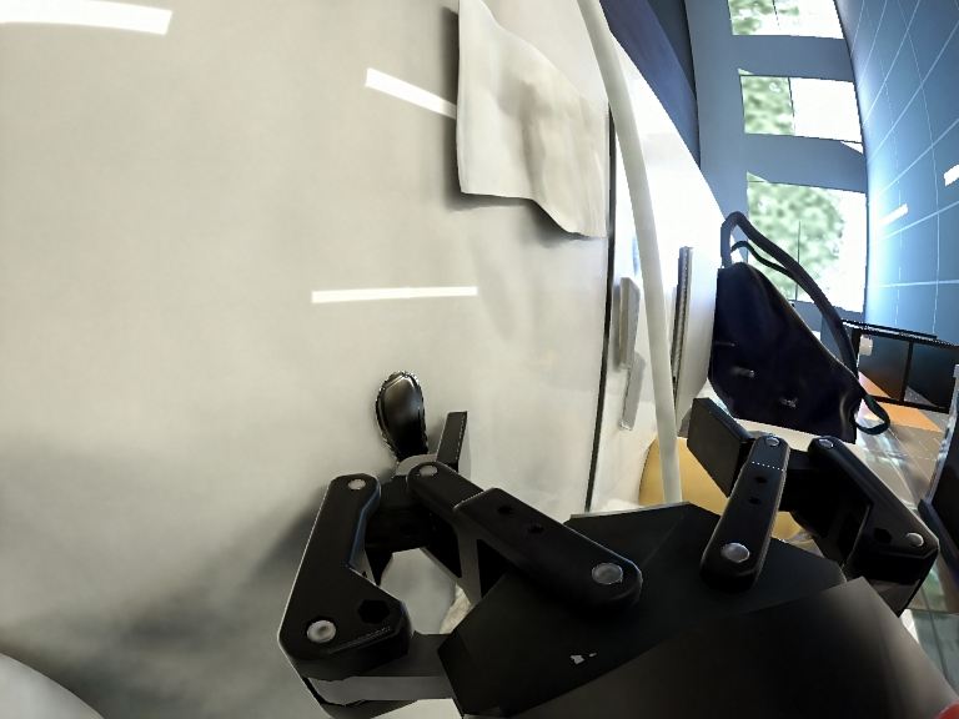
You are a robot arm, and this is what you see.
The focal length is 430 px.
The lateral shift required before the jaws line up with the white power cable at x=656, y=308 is 3 centimetres right.
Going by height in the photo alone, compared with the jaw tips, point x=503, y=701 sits lower.
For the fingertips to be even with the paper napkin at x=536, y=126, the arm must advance 4 centimetres.
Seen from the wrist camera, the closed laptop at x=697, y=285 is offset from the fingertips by 23 centimetres right.
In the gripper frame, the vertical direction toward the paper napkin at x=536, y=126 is up.
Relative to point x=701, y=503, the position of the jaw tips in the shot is higher.
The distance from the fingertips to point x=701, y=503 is 35 centimetres.
